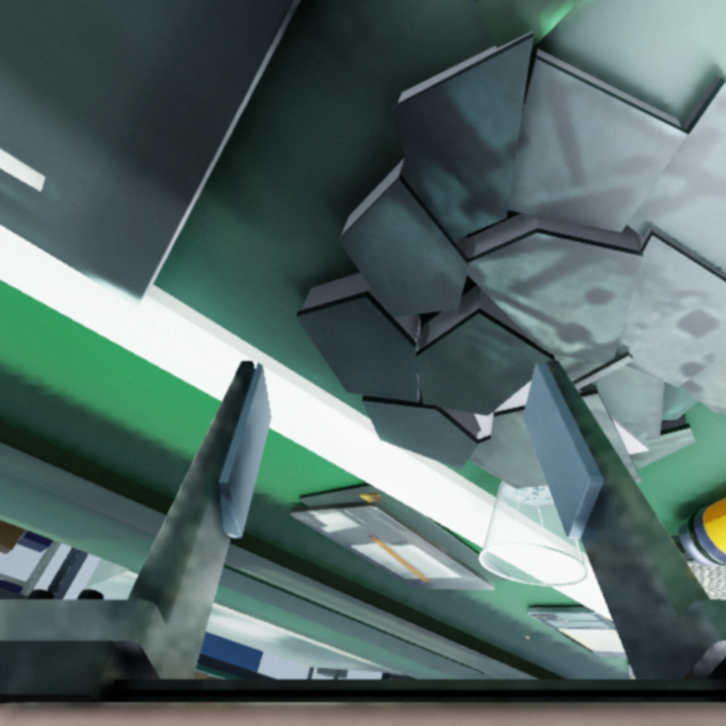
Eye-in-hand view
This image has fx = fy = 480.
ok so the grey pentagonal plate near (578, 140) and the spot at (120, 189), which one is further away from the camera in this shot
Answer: That would be the spot at (120, 189).
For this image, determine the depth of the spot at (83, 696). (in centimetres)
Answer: It's 6.7 cm away.
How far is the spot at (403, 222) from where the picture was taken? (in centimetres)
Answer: It's roughly 16.1 cm from the lens.
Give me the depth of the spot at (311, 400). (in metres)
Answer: It's about 0.278 m away.
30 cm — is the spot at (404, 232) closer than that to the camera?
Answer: yes
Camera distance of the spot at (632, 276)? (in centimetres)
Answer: The camera is 15.8 cm from the spot at (632, 276).
